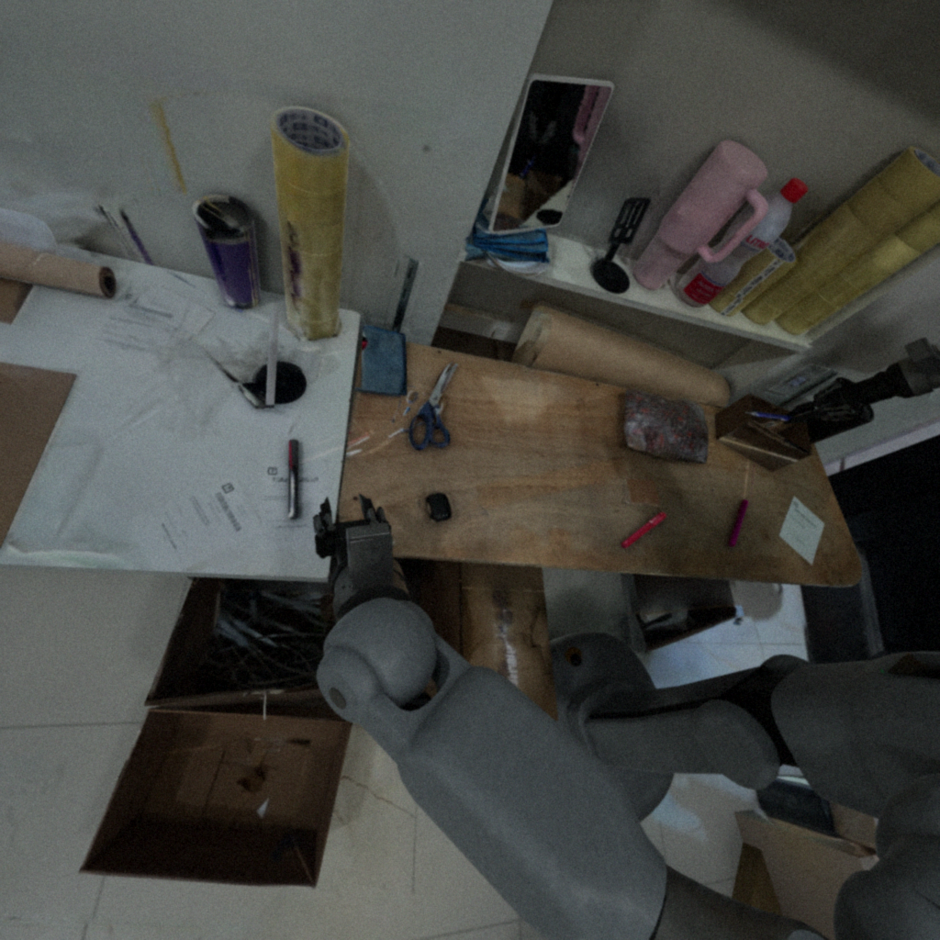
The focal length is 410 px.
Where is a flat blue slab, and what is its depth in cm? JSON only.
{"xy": [382, 349], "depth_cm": 82.6}
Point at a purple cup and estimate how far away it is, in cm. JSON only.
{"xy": [235, 278], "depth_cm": 71.0}
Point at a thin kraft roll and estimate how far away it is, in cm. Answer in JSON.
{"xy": [64, 269], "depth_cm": 65.4}
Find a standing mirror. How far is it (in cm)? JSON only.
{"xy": [552, 158], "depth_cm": 64.6}
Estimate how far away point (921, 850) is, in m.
0.363
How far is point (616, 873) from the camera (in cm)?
26.3
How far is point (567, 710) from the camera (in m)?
1.304
